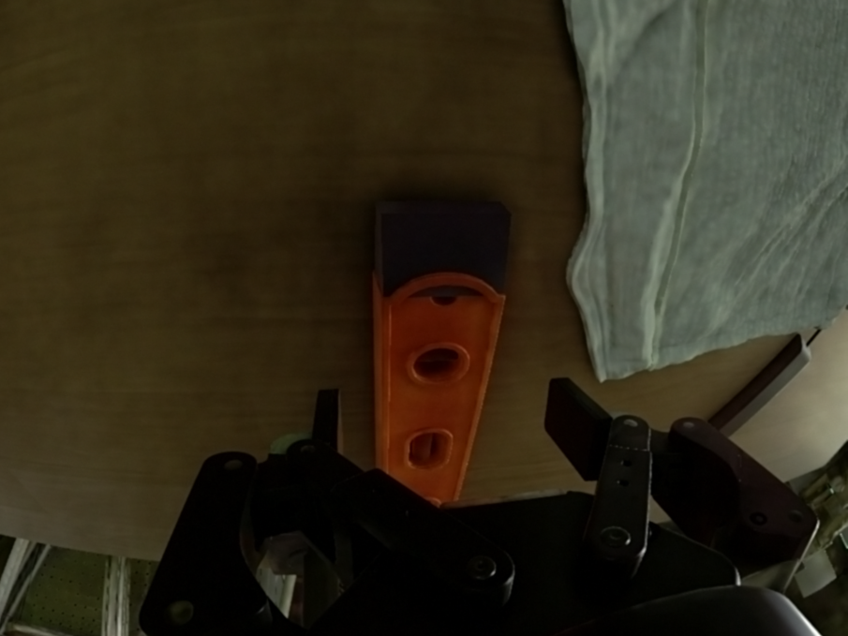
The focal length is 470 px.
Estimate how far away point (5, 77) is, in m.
0.109
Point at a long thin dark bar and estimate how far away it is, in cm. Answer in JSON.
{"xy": [733, 415], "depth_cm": 24.0}
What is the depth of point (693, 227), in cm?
15.5
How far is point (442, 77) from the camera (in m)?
0.126
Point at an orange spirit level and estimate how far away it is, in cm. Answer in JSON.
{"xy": [415, 323], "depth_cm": 16.4}
